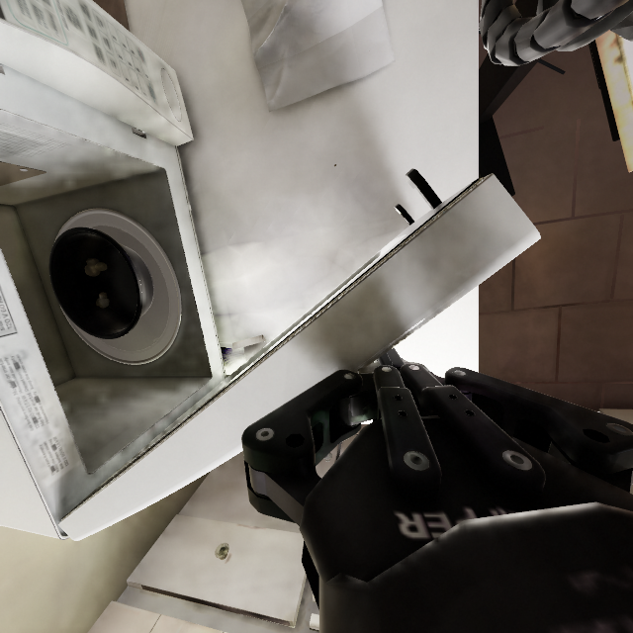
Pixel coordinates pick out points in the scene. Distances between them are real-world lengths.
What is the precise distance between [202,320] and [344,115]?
1.275 feet

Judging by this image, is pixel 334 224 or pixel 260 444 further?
pixel 334 224

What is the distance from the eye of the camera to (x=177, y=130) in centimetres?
38.6

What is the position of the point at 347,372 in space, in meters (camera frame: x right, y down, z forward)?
(0.014, 0.026, 0.121)

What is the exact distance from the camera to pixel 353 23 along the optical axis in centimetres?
34.5

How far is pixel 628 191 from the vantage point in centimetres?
88.9

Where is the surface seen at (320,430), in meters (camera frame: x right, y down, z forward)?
(0.002, 0.045, 0.104)

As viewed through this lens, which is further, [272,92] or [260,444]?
[272,92]

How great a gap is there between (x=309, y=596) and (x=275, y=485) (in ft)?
2.49

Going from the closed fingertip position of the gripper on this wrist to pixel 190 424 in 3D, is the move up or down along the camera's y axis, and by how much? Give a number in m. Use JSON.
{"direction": "down", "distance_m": 0.047}

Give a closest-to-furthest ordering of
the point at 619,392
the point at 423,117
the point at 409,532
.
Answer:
1. the point at 409,532
2. the point at 423,117
3. the point at 619,392

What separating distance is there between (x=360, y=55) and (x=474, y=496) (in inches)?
18.98

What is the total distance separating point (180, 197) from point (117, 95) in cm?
13.7

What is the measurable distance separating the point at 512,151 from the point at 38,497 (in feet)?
4.55

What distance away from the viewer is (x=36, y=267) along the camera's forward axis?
51.0cm

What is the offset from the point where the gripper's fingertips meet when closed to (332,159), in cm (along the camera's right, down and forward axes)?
(-1.6, -25.8, 22.4)

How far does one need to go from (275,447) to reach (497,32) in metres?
0.19

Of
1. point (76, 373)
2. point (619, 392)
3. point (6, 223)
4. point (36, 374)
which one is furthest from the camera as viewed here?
point (619, 392)

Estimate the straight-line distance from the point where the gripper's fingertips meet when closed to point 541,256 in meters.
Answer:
1.18

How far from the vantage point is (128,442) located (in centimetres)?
32.3

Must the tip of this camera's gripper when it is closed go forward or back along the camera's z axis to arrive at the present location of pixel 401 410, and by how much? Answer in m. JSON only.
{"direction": "back", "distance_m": 0.083}

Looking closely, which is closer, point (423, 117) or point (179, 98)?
point (423, 117)

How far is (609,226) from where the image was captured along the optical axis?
92.4 cm

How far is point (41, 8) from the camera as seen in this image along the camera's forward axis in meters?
0.23

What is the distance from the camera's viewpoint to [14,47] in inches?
8.82

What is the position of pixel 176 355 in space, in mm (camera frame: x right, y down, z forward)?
(-258, 72, 488)

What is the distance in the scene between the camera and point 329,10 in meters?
0.34
